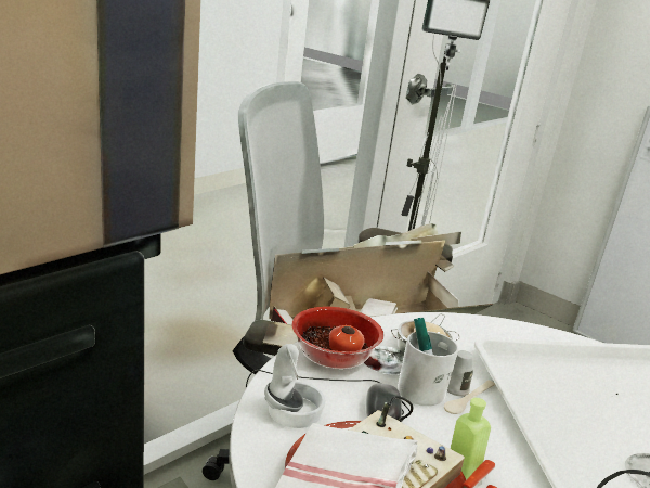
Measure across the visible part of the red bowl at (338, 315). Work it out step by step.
Actual size ≈ 15.5 cm
Edge pixels: (296, 337), (383, 337)
Apparent size = 383 - 296 = 87 px
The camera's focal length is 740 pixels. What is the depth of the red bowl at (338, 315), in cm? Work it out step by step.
Depth = focal length × actual size / apparent size = 740 × 15.5 / 87 = 131.8 cm
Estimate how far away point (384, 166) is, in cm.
224.3
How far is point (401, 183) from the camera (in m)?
2.343
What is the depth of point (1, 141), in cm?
99.7
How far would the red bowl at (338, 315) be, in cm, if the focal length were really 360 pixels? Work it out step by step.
Depth = focal length × actual size / apparent size = 360 × 15.5 / 87 = 64.1 cm
